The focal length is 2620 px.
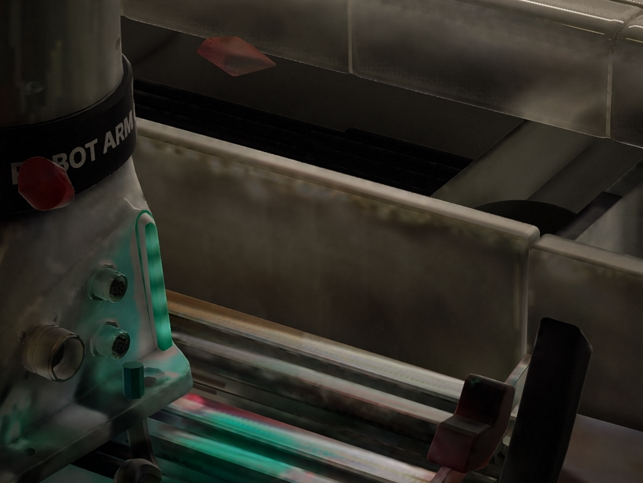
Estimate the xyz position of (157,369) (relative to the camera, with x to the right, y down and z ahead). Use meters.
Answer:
(-0.076, 0.059, 1.210)

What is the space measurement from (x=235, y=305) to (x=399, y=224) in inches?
5.02

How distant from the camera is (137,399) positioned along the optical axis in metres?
1.19

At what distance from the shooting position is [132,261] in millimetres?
1190

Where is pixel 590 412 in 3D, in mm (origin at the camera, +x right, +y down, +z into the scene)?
(132, 84, 1281)

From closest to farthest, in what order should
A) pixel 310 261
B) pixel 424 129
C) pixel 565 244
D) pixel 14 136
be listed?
1. pixel 14 136
2. pixel 565 244
3. pixel 310 261
4. pixel 424 129

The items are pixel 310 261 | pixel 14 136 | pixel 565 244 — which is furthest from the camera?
pixel 310 261

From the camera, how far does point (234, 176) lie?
1347 millimetres

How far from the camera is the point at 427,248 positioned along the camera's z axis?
1297mm

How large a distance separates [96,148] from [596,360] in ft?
0.90

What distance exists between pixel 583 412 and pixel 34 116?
1.060ft

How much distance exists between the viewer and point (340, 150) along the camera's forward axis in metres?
1.56

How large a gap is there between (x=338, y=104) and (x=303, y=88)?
0.03m

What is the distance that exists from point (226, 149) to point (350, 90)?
0.32 metres

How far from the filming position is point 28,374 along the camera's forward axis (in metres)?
1.16

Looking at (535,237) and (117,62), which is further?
(535,237)

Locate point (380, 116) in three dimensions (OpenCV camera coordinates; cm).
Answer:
(3.7, -7.8, 163.4)

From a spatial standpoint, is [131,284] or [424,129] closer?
[131,284]

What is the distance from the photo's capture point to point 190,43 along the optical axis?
1.73 m

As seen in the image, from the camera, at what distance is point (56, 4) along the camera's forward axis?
111.7 centimetres

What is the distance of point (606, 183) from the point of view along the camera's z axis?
154.8 cm

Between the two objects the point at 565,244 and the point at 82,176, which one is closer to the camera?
the point at 82,176

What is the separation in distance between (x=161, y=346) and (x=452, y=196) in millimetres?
281
